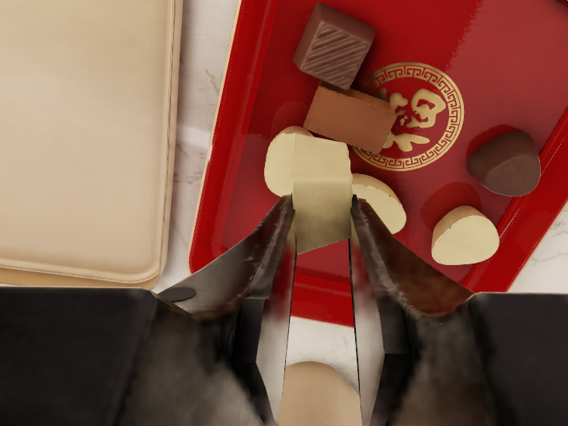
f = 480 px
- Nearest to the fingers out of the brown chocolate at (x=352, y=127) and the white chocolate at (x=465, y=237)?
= brown chocolate
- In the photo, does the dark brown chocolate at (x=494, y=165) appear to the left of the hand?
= no
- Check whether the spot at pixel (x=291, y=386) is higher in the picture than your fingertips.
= no
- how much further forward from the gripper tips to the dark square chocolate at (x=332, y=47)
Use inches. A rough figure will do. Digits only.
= 3
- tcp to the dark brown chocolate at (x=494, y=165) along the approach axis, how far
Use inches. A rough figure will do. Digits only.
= 2
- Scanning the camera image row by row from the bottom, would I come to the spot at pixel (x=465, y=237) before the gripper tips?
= yes
